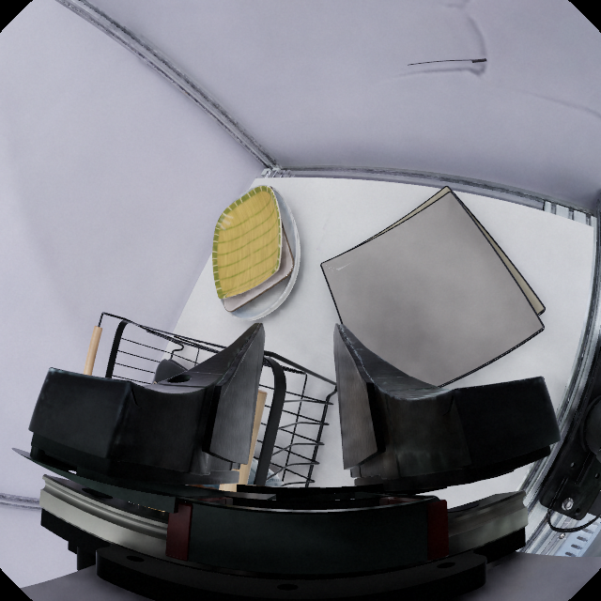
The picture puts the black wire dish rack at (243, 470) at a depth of 15.9 cm.
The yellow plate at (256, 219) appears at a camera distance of 52.8 cm.
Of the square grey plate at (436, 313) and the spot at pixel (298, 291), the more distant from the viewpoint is the spot at pixel (298, 291).
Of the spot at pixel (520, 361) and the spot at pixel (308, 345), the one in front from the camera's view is the spot at pixel (520, 361).
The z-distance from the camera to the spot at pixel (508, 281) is 24.9 cm.
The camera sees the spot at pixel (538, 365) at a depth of 22.1 cm.
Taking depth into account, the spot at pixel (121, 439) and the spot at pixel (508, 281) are 34.0 cm apart.
